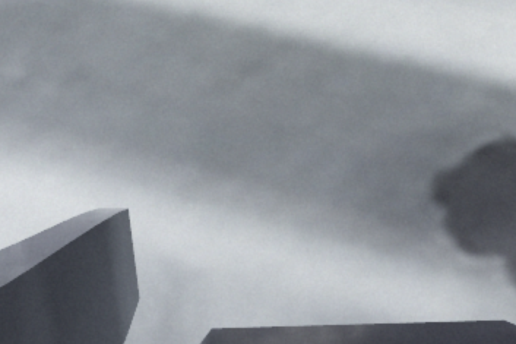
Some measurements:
lateral delta fingertips to the surface at (x=505, y=264) Right 40 millimetres.
The surface at (x=505, y=264): how far in front of the fingers, along the direction the hand points? ~31 millimetres.
